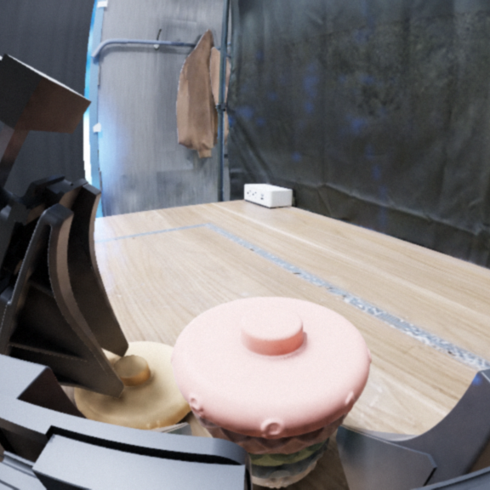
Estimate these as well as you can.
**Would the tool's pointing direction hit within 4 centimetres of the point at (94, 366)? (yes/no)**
No

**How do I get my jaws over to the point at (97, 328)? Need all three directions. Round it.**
Left 12 centimetres, then up 2 centimetres, then forward 7 centimetres

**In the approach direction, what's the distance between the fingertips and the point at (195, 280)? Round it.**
Around 26 centimetres

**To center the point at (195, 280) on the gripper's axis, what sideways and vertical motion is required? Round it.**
Left 9 centimetres, then down 2 centimetres

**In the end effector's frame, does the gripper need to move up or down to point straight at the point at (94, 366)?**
Up

